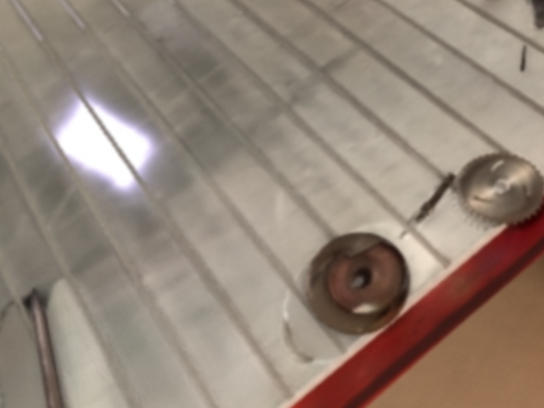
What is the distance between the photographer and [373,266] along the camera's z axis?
35.98 inches

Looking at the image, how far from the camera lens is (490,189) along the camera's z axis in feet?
3.095

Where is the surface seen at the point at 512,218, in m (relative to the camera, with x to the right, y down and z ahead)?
(0.325, 0.019, 0.914)

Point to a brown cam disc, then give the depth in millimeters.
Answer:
(381,255), 917 millimeters

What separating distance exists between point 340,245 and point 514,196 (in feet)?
0.813

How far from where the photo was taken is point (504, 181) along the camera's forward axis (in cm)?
94.4

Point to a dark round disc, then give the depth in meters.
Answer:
[315, 288], 0.936 meters

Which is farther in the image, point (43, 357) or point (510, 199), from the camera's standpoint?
point (43, 357)

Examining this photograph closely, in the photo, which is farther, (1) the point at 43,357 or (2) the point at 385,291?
(1) the point at 43,357

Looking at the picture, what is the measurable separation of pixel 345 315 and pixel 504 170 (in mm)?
305

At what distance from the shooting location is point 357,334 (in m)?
0.896

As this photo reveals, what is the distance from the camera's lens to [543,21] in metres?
1.055

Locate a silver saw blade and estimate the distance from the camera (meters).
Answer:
(488,206), 0.932 meters

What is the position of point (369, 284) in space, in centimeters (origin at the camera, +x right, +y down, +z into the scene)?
(12.9, 10.6, 90.3)

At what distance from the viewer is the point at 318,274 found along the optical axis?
0.944 metres

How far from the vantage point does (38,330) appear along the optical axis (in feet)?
3.354

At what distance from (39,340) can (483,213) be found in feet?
2.193

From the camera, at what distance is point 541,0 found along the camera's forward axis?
1.076 metres

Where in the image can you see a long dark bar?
(38, 310)
